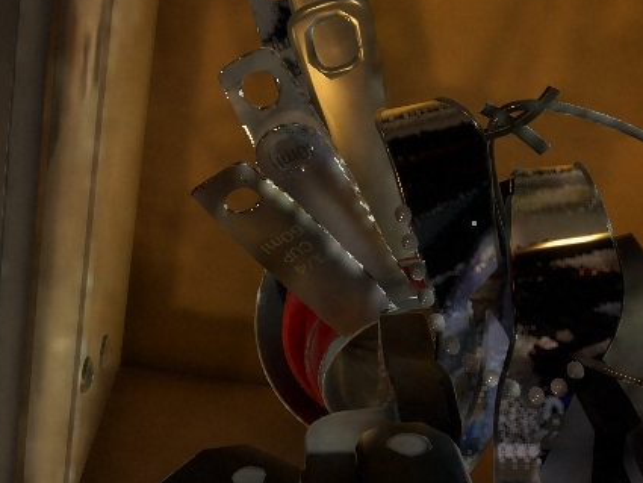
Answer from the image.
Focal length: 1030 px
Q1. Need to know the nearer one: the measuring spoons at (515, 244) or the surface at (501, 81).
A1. measuring spoons at (515, 244)

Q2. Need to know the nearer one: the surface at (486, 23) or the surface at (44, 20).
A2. surface at (44, 20)

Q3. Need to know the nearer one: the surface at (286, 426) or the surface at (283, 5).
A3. surface at (283, 5)

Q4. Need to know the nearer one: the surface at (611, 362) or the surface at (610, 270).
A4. surface at (610, 270)

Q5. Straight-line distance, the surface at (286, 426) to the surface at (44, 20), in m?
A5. 0.166

